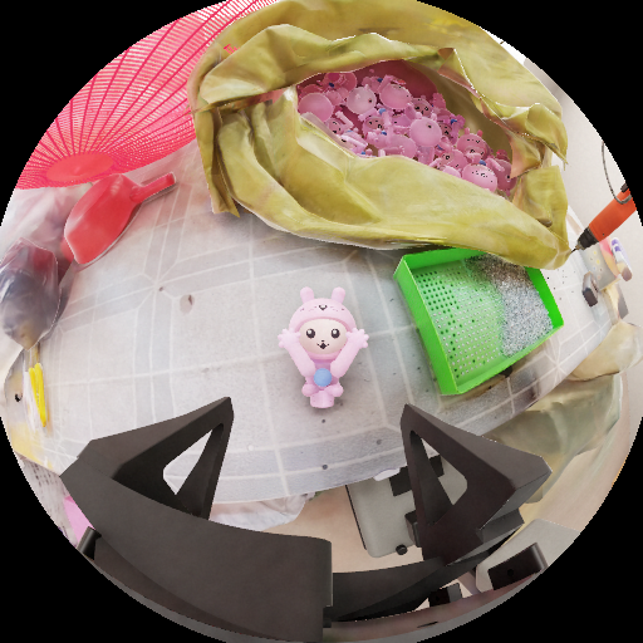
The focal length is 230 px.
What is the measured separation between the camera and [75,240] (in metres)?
0.226

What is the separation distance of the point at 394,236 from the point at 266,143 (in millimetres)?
186

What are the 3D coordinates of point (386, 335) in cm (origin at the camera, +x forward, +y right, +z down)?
(23.2, 6.7, 1.5)

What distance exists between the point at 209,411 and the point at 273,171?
25.2 cm

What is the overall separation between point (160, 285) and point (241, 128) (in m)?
0.224

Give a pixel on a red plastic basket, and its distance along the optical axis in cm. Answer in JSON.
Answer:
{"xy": [177, 118], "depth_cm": 19.4}

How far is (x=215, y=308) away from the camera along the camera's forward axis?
24.1cm

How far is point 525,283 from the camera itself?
0.240 meters

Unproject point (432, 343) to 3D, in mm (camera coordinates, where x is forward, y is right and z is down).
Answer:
(202, 106, 21)

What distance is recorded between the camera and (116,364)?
21.2 centimetres

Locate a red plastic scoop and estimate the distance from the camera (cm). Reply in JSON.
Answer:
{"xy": [114, 196], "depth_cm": 24.8}

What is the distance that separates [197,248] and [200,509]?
0.966 ft

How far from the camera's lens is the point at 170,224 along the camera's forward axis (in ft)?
0.941

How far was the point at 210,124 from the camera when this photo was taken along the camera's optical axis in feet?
0.572

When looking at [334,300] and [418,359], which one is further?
[418,359]

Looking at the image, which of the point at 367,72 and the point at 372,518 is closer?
the point at 367,72

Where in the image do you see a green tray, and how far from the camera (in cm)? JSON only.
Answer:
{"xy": [460, 348], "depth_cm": 21.8}

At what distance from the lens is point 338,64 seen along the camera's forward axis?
0.161 metres

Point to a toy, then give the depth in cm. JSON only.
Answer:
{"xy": [361, 96], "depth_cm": 26.2}

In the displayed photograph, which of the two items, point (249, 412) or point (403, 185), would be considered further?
point (403, 185)

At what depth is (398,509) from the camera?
0.578 meters
